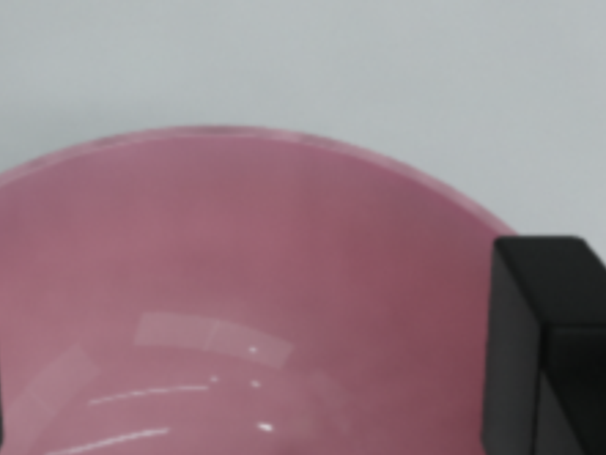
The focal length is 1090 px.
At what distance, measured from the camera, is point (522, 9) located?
35.8 centimetres

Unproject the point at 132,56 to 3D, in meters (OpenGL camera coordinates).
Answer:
(-0.053, 0.054, -0.337)

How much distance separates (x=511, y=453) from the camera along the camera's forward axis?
8.3cm

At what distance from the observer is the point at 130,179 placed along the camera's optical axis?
0.226 metres

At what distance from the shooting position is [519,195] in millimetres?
310

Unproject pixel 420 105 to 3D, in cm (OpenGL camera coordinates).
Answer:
(3.6, 3.7, -33.0)

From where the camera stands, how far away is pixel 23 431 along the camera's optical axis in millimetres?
237

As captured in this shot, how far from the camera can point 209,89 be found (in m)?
0.330

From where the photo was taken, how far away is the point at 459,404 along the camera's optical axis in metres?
0.234

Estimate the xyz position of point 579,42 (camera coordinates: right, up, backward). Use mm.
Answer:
(89, 60, -350)

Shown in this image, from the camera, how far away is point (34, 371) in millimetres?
238

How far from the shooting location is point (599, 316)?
74 mm
